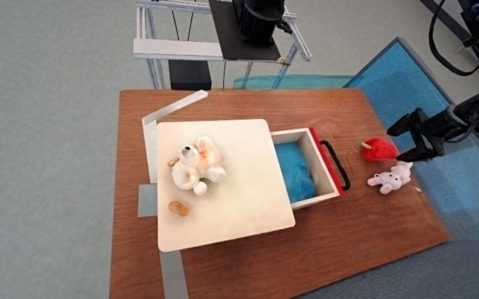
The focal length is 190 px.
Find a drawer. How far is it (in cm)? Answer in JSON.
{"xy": [316, 162], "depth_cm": 29.7}
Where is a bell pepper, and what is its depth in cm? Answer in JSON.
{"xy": [383, 149], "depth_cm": 38.6}
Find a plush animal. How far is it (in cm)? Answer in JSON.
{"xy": [404, 173], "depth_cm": 39.3}
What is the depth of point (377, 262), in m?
0.324
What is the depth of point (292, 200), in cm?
29.4
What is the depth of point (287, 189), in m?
0.299
